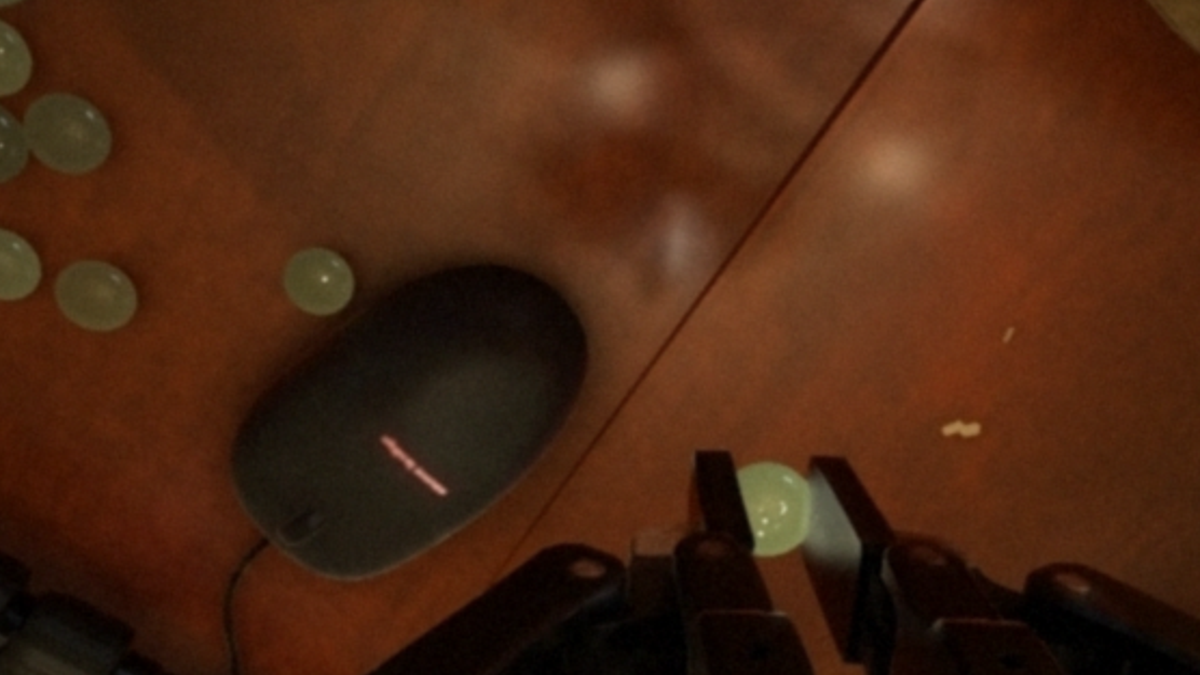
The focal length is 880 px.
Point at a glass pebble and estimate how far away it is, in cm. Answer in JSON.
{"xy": [18, 266], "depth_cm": 22.2}
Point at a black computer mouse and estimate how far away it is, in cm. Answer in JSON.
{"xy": [484, 356], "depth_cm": 21.8}
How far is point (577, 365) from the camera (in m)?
0.235
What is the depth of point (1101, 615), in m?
0.113
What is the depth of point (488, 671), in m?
0.098
